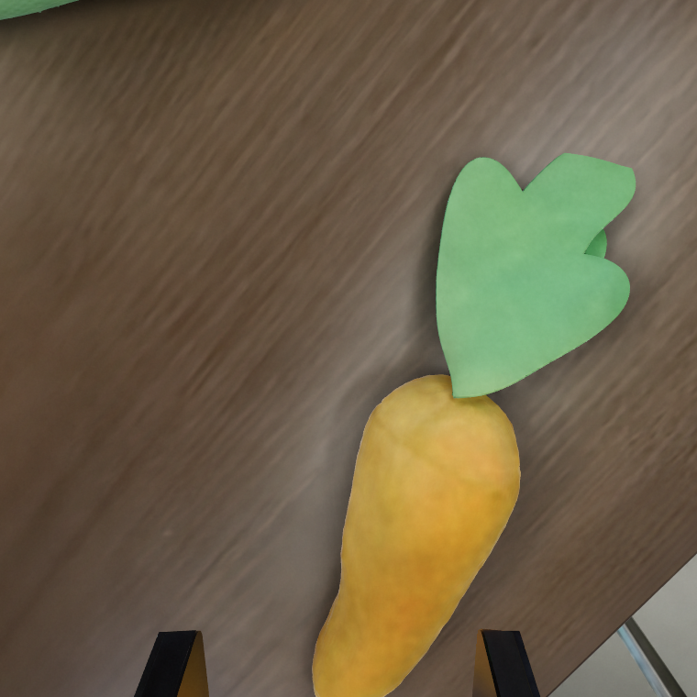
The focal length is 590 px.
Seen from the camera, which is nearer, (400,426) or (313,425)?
(400,426)

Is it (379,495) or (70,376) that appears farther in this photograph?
(70,376)

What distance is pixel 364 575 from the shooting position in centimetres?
15.0

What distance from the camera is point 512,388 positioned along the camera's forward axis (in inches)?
6.32

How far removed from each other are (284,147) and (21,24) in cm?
6.8

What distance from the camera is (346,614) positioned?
0.525 ft

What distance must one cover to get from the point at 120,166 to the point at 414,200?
0.07 m

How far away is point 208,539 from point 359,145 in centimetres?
11.8

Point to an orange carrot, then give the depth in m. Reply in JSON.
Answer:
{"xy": [496, 334], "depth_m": 0.134}

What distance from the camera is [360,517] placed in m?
0.15

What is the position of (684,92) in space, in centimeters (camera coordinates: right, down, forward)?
(8.2, -6.3, 13.7)

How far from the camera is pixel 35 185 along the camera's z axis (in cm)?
14.6

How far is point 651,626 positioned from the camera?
1058 mm

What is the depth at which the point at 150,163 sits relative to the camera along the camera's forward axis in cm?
14.4

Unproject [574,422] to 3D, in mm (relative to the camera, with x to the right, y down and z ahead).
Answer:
(63, 20, 163)

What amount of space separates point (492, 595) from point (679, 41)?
0.16 metres

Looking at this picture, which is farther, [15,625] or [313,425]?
[15,625]

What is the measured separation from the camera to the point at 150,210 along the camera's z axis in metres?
0.15
